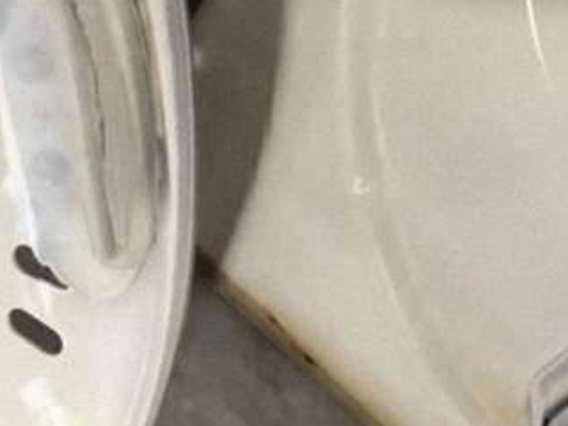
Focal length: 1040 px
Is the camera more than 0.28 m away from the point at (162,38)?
No.

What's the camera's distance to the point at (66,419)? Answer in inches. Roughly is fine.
10 in.

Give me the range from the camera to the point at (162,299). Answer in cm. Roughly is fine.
22 cm.

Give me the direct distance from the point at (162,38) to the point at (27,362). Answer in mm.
92 mm.

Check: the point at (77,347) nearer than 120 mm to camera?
No.

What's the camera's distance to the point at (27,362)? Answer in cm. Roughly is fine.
25 cm.

